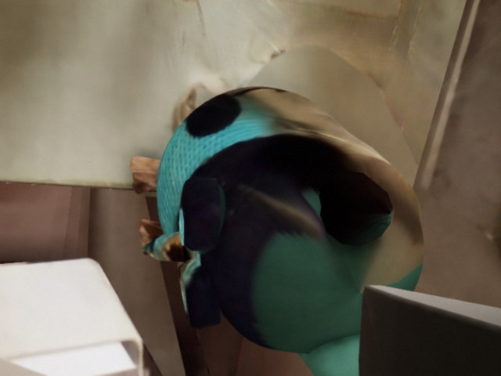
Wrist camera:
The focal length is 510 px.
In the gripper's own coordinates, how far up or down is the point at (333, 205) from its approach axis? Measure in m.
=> You'd move 0.013 meters down.
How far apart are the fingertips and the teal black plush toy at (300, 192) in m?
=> About 0.120 meters from the teal black plush toy.
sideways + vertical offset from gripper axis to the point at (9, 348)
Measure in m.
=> Slide 0.148 meters left and 0.152 meters down.
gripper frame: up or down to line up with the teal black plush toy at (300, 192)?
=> Go down.
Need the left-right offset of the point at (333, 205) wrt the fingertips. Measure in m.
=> 0.042 meters right or so.
